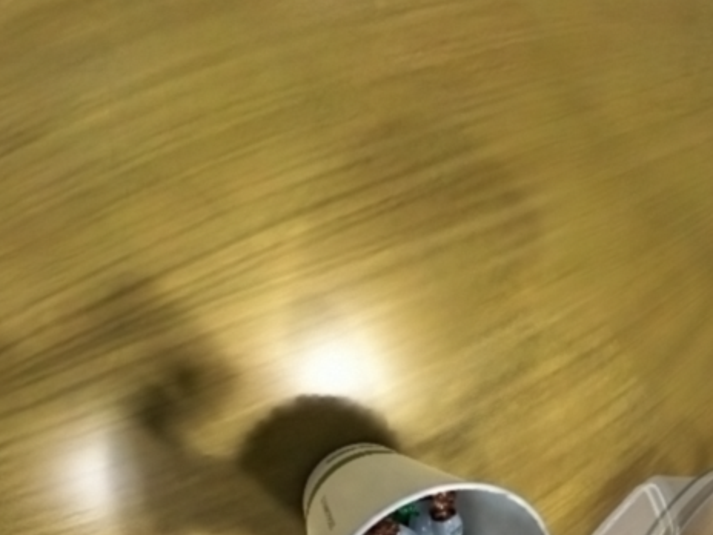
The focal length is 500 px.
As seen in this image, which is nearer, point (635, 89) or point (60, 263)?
point (60, 263)

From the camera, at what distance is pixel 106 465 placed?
0.21m

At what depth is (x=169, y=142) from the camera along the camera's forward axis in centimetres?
23.5

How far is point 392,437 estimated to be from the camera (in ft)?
0.82

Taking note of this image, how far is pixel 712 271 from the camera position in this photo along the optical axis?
1.064 ft

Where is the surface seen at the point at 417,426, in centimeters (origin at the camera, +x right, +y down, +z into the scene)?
(3.2, 8.3, 25.4)

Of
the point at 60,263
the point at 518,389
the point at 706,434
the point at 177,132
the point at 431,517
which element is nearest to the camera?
the point at 431,517

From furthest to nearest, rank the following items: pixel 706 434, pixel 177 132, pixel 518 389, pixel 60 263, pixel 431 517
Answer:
1. pixel 706 434
2. pixel 518 389
3. pixel 177 132
4. pixel 60 263
5. pixel 431 517

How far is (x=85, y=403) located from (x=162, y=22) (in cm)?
20.3

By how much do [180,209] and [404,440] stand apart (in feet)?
0.54

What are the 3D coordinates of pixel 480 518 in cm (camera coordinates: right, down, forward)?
(5.3, 10.7, 19.1)

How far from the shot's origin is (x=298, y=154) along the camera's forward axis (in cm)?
25.1

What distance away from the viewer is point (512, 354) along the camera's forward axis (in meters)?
0.27

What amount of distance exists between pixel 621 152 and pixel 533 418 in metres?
0.19

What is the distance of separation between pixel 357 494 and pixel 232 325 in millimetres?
105

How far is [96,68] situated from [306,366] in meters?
0.19

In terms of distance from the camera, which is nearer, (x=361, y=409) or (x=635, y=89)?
(x=361, y=409)

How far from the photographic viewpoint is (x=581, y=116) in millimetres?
301

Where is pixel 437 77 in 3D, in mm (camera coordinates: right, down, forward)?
(47, -110, 276)

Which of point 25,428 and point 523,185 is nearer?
point 25,428

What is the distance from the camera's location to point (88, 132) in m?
0.23

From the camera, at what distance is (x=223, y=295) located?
0.24 meters

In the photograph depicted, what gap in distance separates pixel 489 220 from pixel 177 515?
0.23m
